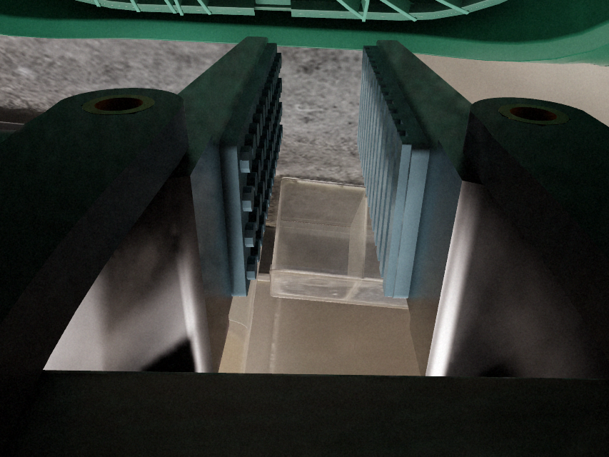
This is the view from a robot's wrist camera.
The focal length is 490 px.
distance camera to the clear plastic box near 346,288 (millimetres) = 415
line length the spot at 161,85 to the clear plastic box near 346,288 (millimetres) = 216
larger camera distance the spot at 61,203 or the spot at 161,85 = spot at 161,85
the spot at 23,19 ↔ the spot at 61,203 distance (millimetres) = 135
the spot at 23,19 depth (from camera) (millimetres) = 135
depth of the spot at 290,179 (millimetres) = 404
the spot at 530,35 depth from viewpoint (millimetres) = 129
